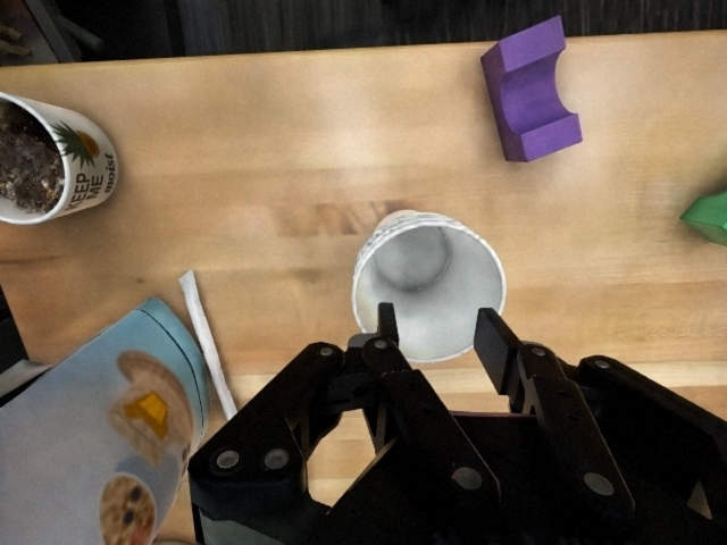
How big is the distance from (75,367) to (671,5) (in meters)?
1.644

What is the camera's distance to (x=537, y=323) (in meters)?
0.313

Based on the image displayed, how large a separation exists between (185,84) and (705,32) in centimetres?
36.6

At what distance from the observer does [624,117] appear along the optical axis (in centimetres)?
26.0

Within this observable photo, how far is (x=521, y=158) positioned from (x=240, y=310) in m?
0.254

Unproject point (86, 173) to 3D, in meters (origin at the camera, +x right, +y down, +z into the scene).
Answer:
(-0.187, -0.067, 0.240)

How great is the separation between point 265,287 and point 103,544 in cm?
18.4

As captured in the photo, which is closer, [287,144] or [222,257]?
[287,144]

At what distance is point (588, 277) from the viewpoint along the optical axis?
299 mm

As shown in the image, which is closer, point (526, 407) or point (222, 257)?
point (526, 407)

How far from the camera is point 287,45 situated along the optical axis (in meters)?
1.138

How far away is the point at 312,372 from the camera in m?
0.104

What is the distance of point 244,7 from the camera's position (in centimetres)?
110.7

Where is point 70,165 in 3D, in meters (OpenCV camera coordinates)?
(-0.186, -0.068, 0.225)

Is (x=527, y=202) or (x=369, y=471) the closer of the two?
(x=369, y=471)

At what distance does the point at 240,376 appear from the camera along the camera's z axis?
1.103 feet

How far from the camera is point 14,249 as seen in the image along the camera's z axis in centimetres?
30.0
